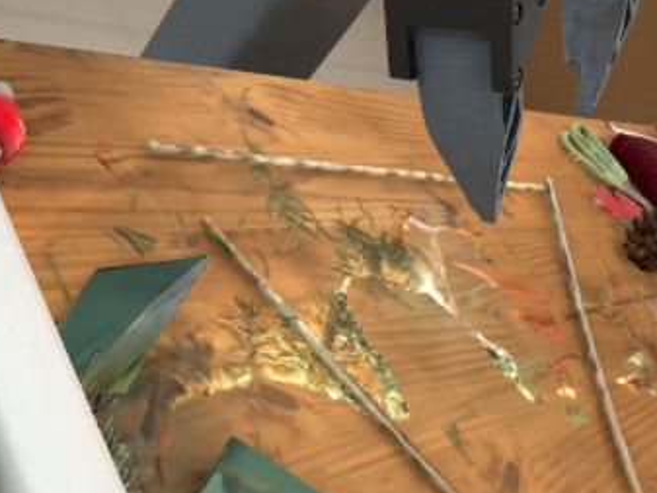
Input: What's the z-distance of the light green scissors at (605, 166) from the camera? Report lengths in inches. Number only.
Output: 36.5
Input: So how far away from us is the brown pine cone at (650, 254) in this picture? Report lengths in inches. Number only.
Output: 31.9
Input: How far is the light green scissors at (605, 166) away from the point at (422, 149)? Report lengths in inches. Number only.
Output: 11.6
Input: How big is the depth gap between the point at (289, 149) and the point at (445, 441)? Report lengths in inches. Number only.
Output: 4.1
Input: What's the camera's distance to the thin stick at (357, 392)? Report lengths in inches. Number only.
Output: 18.2
Input: Range to the point at (552, 277)? Report lengths in inches. Number only.
Output: 27.7
Input: What's the extra depth of the point at (422, 149) beyond the point at (28, 73)? Report lengths in inches. Number only.
Output: 9.2
